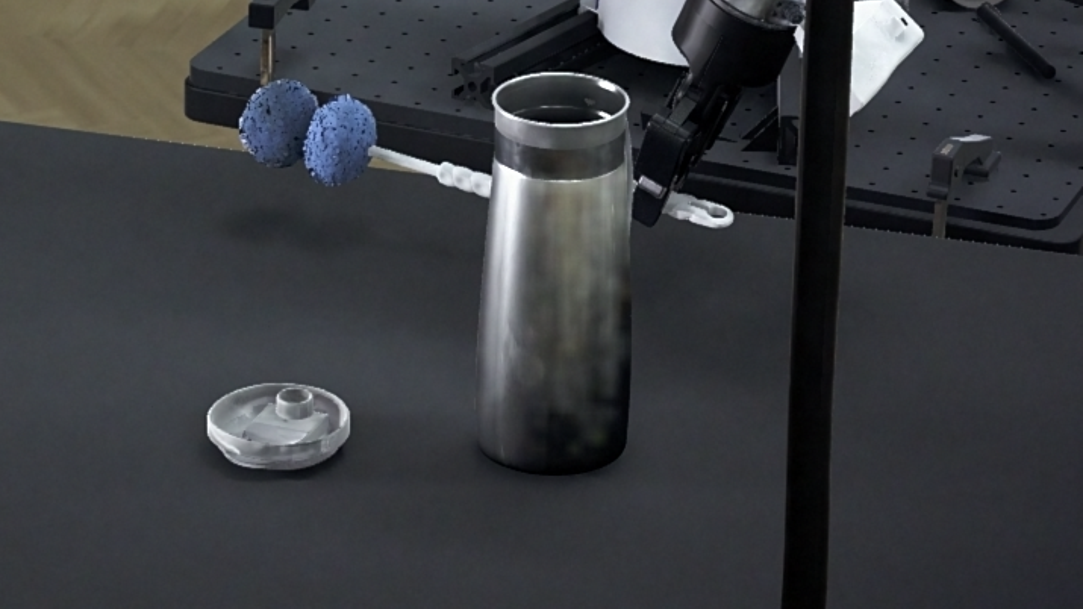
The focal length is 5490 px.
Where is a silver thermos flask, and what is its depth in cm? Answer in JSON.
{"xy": [567, 379], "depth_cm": 330.3}
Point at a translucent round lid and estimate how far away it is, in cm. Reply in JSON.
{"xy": [291, 421], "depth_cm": 337.3}
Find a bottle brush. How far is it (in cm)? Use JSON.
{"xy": [264, 126], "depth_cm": 364.3}
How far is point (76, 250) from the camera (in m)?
3.635
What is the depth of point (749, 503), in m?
3.299
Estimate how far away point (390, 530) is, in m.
3.263
